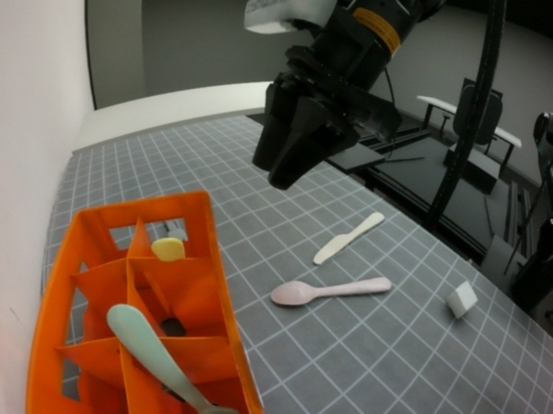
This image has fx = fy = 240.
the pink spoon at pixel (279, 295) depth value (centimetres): 26.9
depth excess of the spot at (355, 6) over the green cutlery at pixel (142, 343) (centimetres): 3.9
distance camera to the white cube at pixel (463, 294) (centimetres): 24.2
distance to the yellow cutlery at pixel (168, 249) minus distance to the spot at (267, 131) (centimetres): -5.5
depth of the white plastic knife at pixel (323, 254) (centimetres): 33.0
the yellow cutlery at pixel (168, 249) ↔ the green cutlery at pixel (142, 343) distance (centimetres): 6.0
